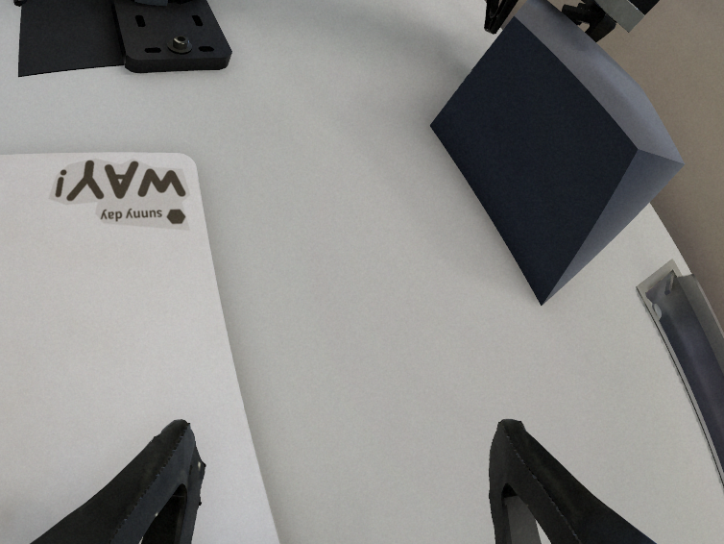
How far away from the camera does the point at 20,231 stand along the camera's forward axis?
0.148m

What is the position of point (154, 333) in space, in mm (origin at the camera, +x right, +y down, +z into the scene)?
(-76, 23, 158)

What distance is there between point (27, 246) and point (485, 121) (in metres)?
0.276

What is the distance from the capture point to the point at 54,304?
0.144m

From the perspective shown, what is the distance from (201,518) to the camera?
0.439 feet

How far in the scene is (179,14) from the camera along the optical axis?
0.862ft

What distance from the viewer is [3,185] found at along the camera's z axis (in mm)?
152

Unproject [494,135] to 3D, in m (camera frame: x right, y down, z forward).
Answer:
(0.090, -0.091, 0.292)

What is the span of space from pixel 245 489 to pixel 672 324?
0.511 m

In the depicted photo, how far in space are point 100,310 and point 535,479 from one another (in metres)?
0.151

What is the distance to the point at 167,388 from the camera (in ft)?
0.494

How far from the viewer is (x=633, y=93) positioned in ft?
1.027

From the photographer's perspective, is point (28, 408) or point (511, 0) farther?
point (511, 0)

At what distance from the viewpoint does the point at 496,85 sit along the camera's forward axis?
0.919 feet

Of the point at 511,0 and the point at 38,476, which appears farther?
the point at 511,0

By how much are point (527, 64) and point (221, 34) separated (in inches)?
7.86
